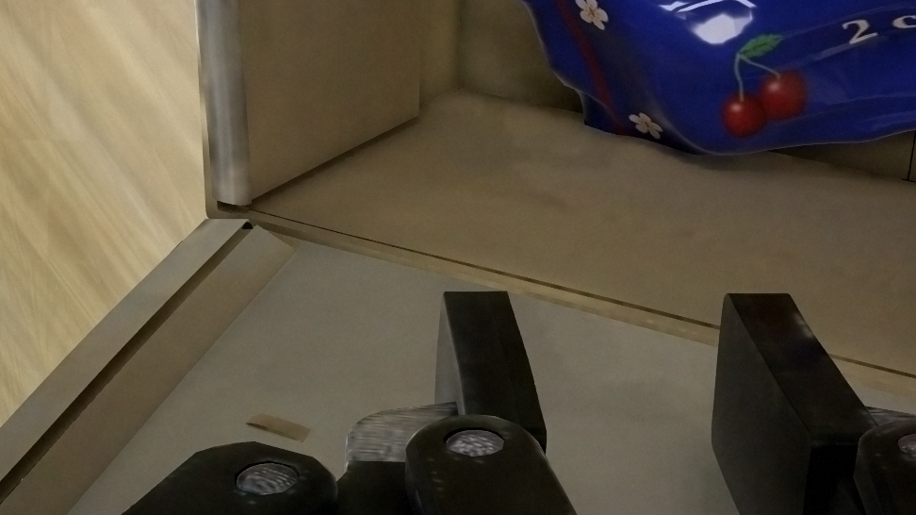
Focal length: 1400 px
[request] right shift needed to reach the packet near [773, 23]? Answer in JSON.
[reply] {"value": true}
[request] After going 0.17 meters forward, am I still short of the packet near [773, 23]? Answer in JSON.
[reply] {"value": false}
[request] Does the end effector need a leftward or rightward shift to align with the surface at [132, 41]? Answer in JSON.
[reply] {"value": "left"}
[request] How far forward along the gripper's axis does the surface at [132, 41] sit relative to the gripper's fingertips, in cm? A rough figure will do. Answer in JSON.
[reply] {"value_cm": 28}
